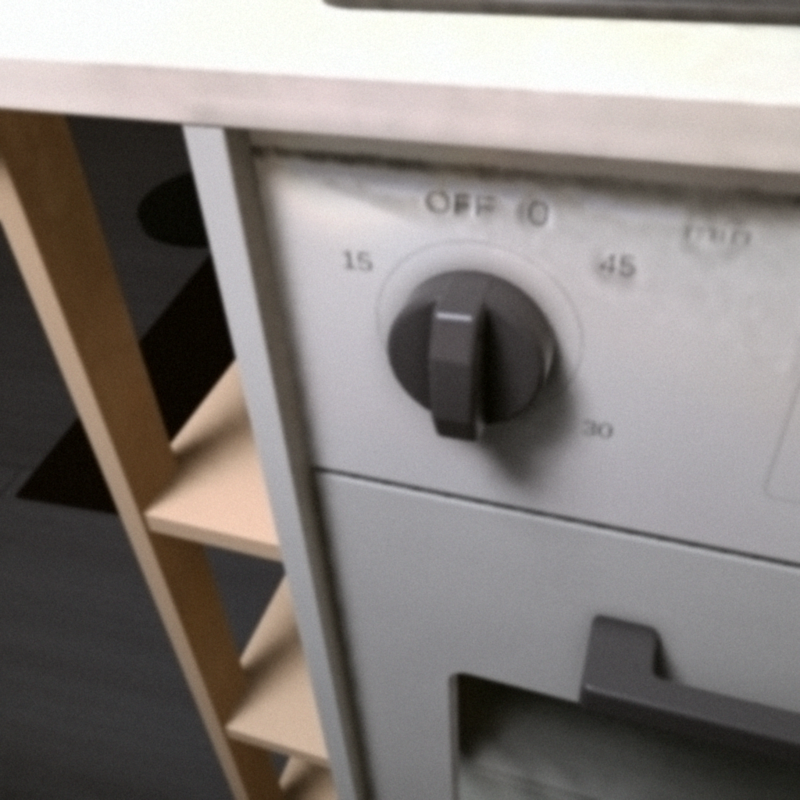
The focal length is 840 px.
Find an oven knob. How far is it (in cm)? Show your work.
Pixel: (469, 348)
Opposite edges: (421, 282), (521, 413)
Apparent size = √((521 - 421)² + (413 - 282)²) = 165 px
True size ≈ 4.0 cm
Distance = focal length × true size / apparent size = 840 × 4.0 / 165 = 20.4 cm
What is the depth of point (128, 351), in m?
0.309
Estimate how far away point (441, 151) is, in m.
0.182
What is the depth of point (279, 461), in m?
0.253
